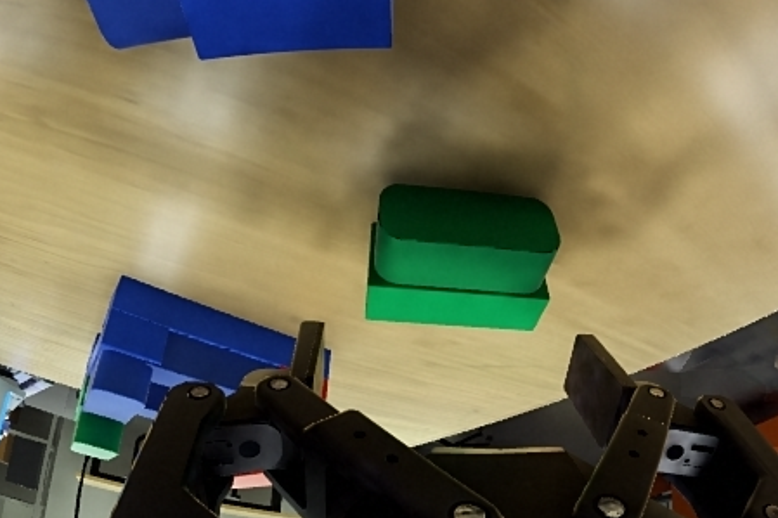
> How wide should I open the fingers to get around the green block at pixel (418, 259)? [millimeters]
61 mm
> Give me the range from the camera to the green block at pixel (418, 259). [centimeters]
14.9 cm
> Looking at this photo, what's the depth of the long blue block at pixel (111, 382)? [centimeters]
20.2 cm
